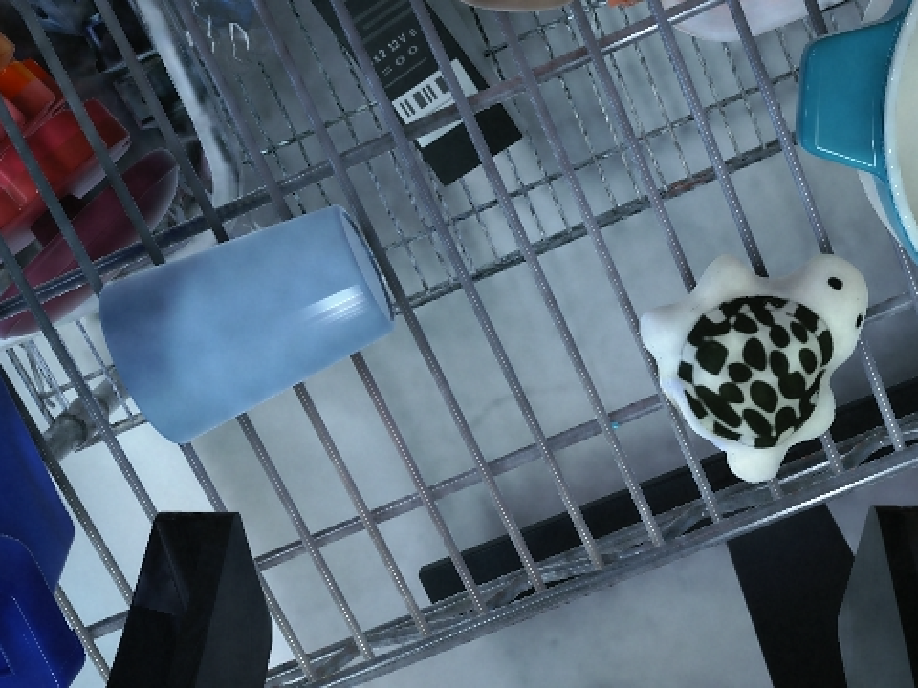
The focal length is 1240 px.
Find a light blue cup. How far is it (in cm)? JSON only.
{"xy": [188, 335], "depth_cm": 32.2}
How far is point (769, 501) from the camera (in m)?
0.383
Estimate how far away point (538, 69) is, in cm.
35.1
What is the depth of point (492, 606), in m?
0.401
